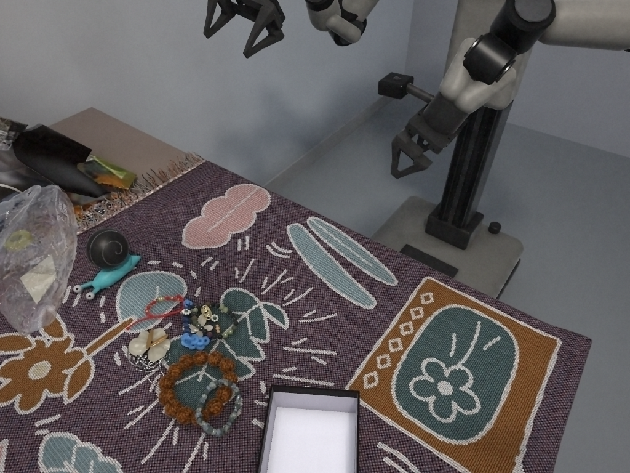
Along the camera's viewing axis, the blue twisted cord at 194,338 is 56.7 centimetres out.
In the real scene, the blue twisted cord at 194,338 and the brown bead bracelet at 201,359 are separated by 3.5 centimetres, point to point.
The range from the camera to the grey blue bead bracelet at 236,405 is 51.3 centimetres.
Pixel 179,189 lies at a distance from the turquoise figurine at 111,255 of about 25.2 centimetres.
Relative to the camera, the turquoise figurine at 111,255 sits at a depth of 61.7 centimetres.
